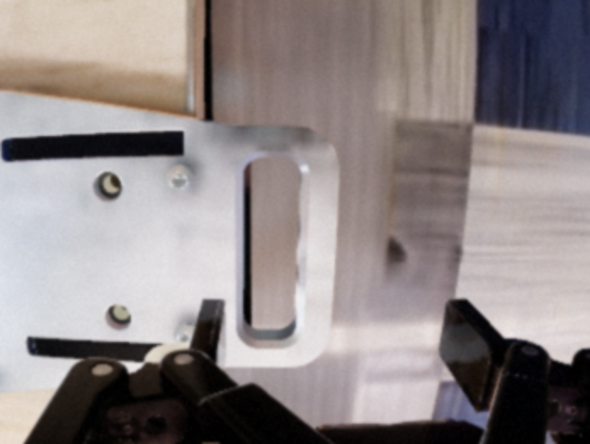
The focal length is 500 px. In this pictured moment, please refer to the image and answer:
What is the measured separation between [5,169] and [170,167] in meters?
0.088

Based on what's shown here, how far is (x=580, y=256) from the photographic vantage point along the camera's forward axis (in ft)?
3.587

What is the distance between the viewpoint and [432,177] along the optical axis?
40.16 inches

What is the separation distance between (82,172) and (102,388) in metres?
0.158

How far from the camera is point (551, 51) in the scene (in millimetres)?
971

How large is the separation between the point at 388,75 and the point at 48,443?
0.978 metres

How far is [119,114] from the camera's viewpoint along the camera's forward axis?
0.724ft

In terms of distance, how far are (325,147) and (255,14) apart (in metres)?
0.782

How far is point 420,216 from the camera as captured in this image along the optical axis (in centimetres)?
103.9

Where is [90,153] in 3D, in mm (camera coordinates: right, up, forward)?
(-98, 34, 224)

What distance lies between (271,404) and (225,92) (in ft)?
3.007

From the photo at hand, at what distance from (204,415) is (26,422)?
0.883 feet

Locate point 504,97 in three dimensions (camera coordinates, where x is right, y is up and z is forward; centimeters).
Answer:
(45.3, 26.9, 98.9)

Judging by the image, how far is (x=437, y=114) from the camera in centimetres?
98.9

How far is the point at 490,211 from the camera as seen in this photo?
1.047 metres

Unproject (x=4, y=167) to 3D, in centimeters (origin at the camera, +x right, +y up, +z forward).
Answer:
(-14.7, 3.0, 22.1)

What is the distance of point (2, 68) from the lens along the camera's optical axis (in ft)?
0.748

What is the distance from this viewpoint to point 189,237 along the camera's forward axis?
0.779 feet
